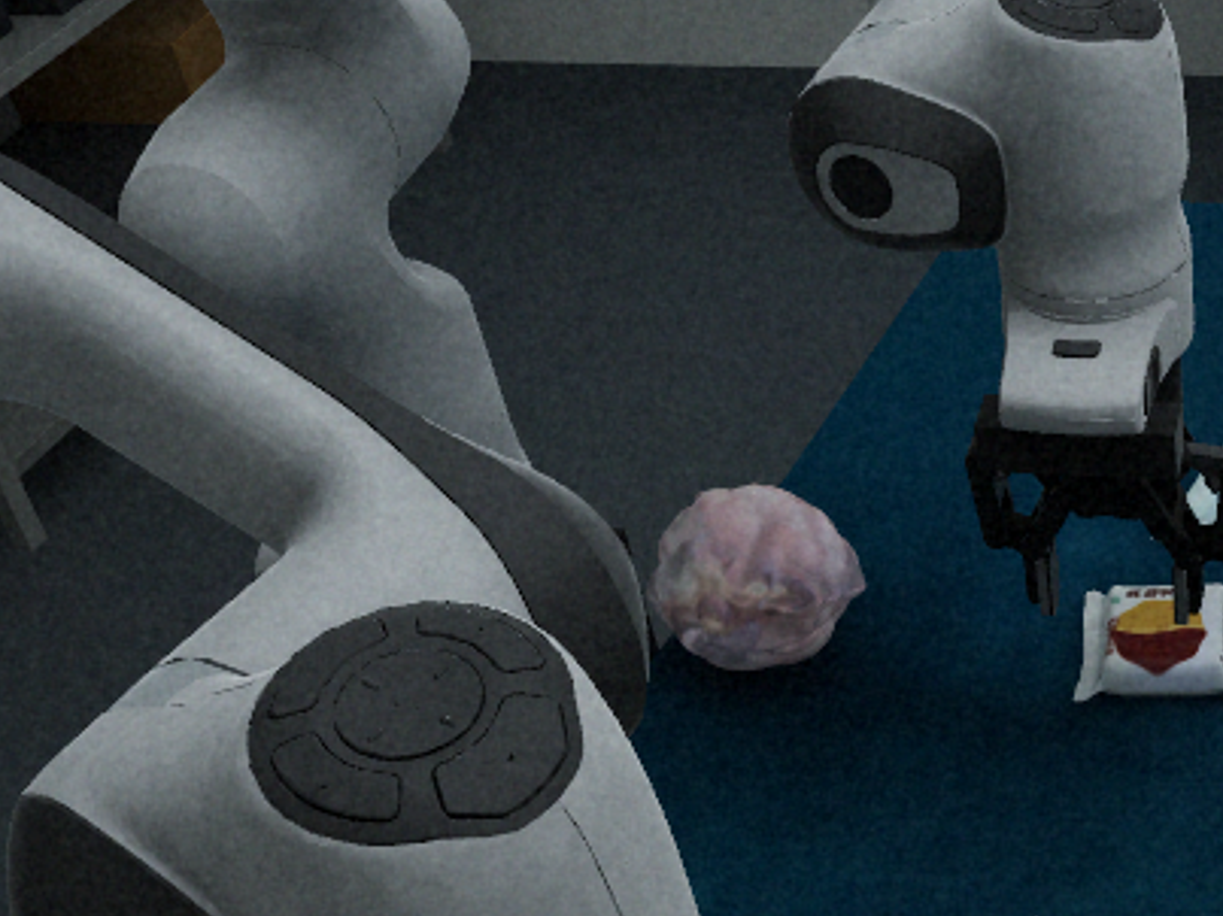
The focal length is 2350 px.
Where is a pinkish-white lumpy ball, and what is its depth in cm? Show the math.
Position in the image: (775, 565)
Opposite edges: (671, 521), (831, 634)
Apparent span = √((831 - 671)² + (634 - 521)²) = 196 px
Physical span ≈ 11.2 cm
Depth = focal length · physical span / apparent span = 2350 · 11.2 / 196 = 134.3 cm
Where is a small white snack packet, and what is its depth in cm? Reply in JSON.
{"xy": [1218, 653], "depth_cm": 126.2}
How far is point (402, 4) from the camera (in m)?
1.229
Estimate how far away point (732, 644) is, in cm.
130.2
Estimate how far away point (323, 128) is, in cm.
118.2
